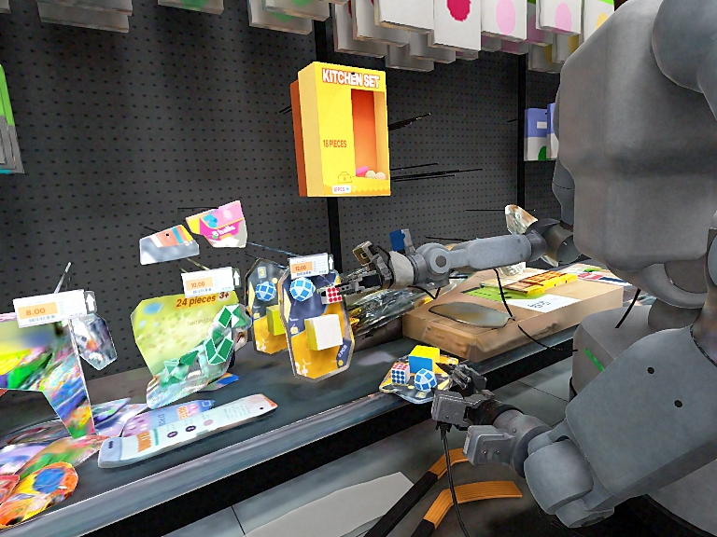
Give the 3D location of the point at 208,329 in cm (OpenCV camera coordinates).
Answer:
(-30.0, 12.3, 83.4)

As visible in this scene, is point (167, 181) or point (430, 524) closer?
point (430, 524)

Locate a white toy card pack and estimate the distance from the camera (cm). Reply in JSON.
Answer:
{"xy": [250, 405], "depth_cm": 77.6}

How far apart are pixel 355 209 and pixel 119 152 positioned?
660 mm

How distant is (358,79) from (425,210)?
705 millimetres

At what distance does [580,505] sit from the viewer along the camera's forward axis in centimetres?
44.9

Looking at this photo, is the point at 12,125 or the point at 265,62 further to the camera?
the point at 265,62

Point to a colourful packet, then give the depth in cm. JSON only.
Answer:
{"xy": [14, 508], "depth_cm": 55.2}

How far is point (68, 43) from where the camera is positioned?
0.896 metres

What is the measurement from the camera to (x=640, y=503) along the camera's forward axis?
618 mm

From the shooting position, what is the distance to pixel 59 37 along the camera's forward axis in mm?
887

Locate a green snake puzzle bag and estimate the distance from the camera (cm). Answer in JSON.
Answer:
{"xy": [196, 333], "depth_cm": 82.7}

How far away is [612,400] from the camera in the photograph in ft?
1.304

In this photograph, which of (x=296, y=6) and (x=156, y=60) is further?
(x=156, y=60)

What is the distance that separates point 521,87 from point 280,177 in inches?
42.99

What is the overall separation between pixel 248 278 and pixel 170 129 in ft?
1.415

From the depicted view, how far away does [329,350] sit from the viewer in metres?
0.825

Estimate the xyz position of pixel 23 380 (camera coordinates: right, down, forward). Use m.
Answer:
(-0.490, 0.165, 0.608)

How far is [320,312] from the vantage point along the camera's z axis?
826mm

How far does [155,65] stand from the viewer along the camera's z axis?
0.988 metres
